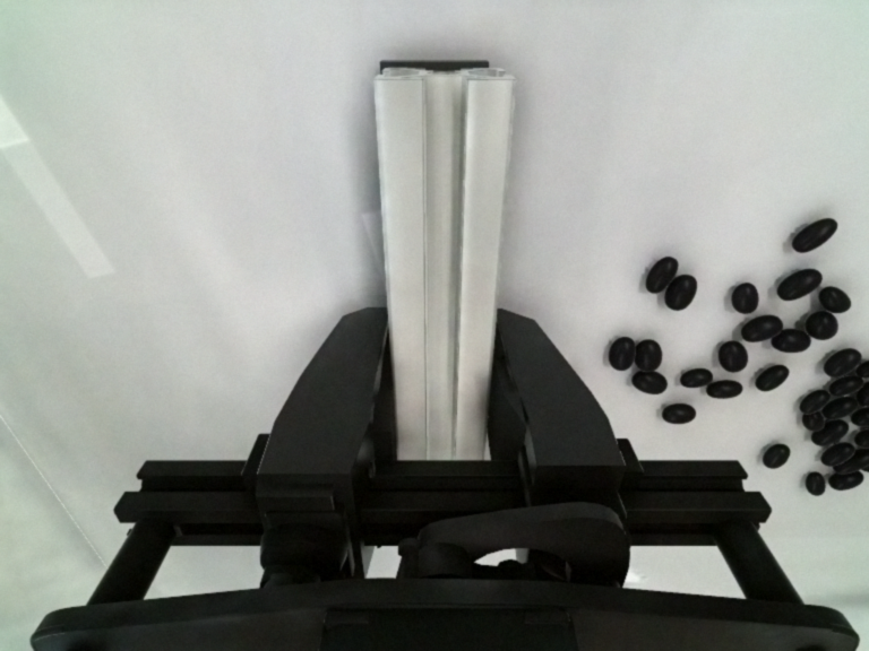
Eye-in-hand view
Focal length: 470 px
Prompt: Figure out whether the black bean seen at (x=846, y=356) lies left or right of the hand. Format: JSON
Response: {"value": "right"}

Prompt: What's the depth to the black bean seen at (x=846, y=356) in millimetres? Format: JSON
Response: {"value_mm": 117}

